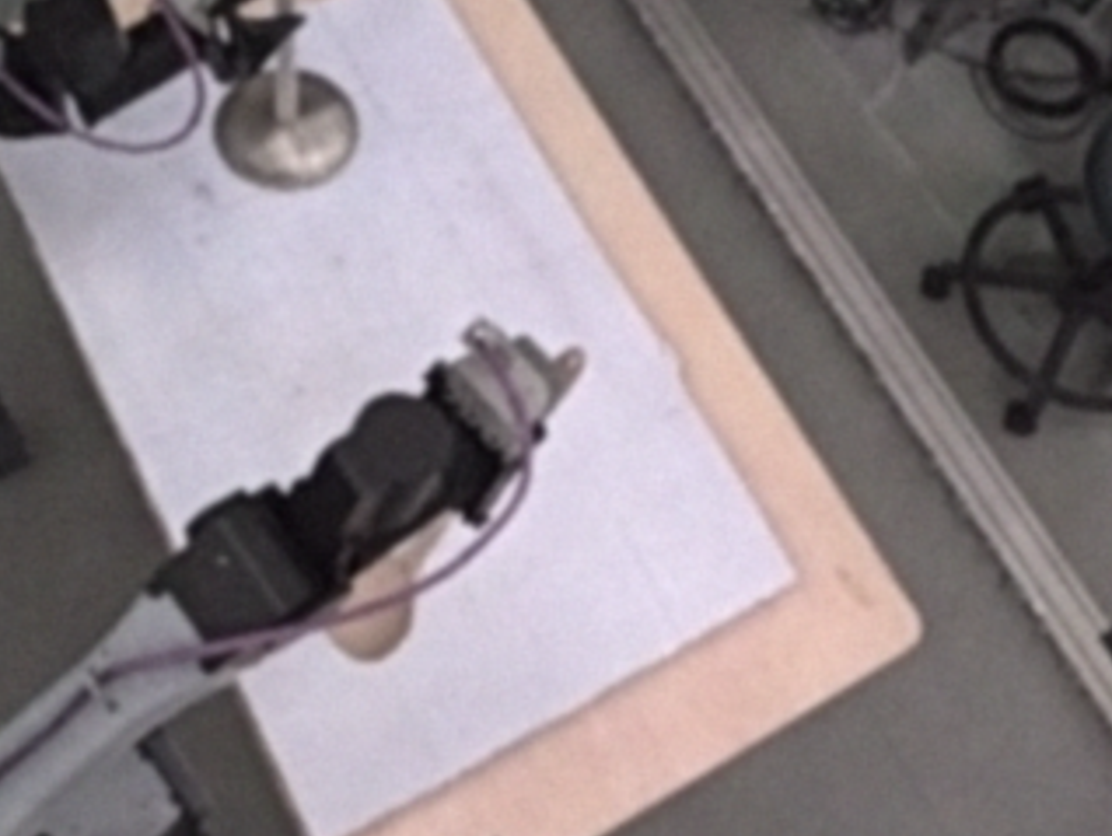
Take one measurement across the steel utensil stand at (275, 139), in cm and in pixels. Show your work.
True span ≈ 14.5 cm
Opposite edges: (238, 175), (335, 84)
Apparent span = sqrt((335 - 238)^2 + (175 - 84)^2) = 133 px
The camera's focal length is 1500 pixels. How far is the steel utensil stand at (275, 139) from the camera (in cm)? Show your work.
Distance = focal length * true span / apparent span = 1500 * 14.5 / 133 = 163.5 cm
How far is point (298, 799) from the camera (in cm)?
125.9
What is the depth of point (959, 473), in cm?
216.8
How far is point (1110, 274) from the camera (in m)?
2.161
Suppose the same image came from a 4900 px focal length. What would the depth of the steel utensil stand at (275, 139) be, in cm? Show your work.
Distance = focal length * true span / apparent span = 4900 * 14.5 / 133 = 534.2 cm
